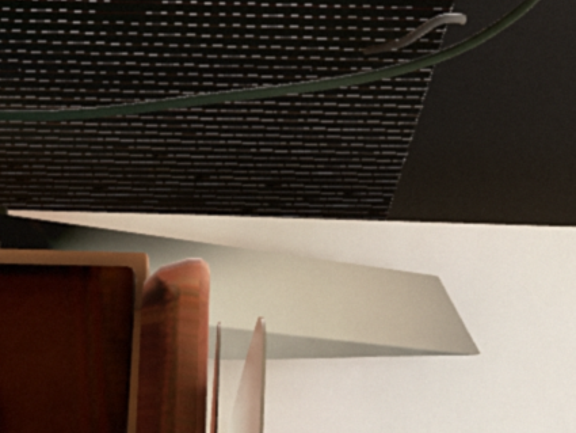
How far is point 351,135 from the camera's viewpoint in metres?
0.87

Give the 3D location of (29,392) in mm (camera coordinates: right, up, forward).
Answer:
(-76, -51, 281)

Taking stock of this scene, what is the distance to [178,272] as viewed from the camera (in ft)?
0.97

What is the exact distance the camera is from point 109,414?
0.918ft

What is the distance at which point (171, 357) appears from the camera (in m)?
0.28

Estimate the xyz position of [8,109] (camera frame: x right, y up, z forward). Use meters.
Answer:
(-0.237, 0.091, 0.827)

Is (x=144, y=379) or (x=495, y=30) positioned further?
(x=495, y=30)

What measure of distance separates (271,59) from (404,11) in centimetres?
11.0

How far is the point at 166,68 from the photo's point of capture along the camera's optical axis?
2.569 ft

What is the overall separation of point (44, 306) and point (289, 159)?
0.61 meters

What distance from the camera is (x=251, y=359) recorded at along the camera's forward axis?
9.92 inches

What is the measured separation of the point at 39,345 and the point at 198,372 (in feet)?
0.16

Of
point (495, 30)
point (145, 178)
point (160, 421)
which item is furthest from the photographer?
point (145, 178)

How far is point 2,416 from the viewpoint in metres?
0.28

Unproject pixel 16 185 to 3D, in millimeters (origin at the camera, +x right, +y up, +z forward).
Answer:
(-261, 30, 935)

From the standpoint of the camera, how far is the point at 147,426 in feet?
0.89

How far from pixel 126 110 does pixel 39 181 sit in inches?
8.32

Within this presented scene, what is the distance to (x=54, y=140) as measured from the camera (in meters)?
0.87

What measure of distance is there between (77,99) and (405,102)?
272 millimetres

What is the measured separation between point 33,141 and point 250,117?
7.78 inches

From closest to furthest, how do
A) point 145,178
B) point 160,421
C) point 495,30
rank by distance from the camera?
1. point 160,421
2. point 495,30
3. point 145,178

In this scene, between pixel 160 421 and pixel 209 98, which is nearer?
pixel 160 421
